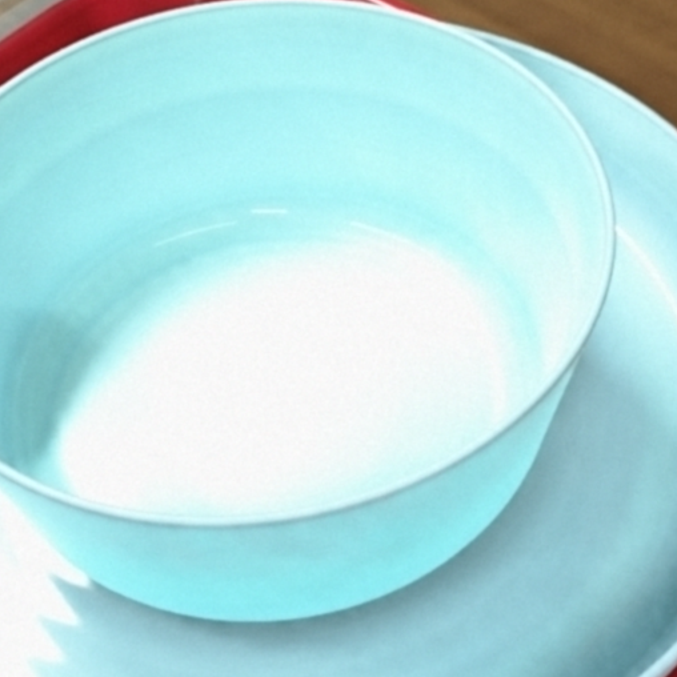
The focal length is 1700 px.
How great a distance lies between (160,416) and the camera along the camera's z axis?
0.310 meters

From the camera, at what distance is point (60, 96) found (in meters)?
0.312

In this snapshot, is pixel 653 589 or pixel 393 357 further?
pixel 393 357

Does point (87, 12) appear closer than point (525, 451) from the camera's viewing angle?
No

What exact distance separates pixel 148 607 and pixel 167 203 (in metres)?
0.085

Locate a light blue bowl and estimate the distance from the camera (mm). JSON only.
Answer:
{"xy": [385, 239], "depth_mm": 335}

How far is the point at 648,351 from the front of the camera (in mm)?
317

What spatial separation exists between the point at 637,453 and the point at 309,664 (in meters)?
0.070

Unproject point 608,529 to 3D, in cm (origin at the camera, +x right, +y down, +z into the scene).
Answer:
(4.6, 3.3, 29.2)

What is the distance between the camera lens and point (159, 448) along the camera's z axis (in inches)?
12.02

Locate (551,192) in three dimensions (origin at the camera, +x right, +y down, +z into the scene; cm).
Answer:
(3.7, -2.6, 29.6)

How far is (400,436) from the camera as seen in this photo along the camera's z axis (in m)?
0.303

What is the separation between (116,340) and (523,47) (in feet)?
0.337

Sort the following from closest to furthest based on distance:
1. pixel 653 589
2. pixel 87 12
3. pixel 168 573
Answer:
pixel 168 573 → pixel 653 589 → pixel 87 12

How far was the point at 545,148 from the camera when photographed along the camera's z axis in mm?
296

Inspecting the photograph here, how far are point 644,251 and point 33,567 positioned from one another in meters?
0.132

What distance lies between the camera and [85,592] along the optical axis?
0.291m

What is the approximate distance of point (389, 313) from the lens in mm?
323
